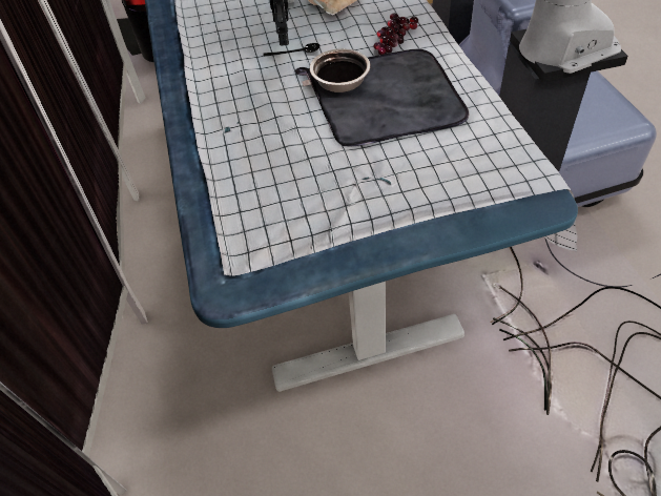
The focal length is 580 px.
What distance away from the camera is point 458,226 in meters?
1.03

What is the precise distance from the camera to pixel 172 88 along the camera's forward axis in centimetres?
132.9

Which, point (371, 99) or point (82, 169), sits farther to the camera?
point (82, 169)

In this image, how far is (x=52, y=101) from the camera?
4.428 feet

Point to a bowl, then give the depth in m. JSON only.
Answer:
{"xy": [352, 69], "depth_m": 1.290}

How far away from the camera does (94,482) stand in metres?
1.20

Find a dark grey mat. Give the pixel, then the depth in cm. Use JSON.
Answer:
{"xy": [387, 108], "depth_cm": 122.2}

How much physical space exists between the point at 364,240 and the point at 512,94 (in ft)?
2.11

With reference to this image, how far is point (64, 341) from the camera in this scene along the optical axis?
1.28 metres

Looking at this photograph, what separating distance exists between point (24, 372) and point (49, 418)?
13.8 centimetres

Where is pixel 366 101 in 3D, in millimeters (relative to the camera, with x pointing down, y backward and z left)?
(-319, -1242, -80)

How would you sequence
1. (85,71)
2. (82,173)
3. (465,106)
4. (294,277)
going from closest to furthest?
(294,277) → (465,106) → (82,173) → (85,71)

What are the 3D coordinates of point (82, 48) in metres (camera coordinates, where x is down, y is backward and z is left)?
(-0.604, -1.754, 0.745)

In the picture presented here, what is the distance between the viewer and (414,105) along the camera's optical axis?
4.009ft

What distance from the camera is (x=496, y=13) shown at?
144.2cm

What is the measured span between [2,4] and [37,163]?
32.2 centimetres

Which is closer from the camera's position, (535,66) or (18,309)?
(18,309)

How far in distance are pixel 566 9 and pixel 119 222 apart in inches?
52.21

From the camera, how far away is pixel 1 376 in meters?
1.06
